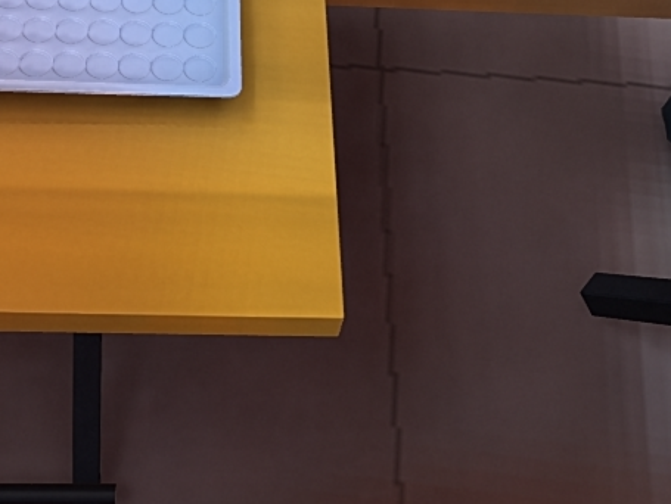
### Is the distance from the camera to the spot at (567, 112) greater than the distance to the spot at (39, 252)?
yes

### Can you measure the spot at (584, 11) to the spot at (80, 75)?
868 millimetres

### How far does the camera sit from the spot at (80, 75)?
467 millimetres

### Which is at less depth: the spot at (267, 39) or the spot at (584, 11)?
the spot at (267, 39)

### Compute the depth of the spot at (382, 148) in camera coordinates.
1135 millimetres

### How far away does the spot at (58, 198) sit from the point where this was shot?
456 millimetres

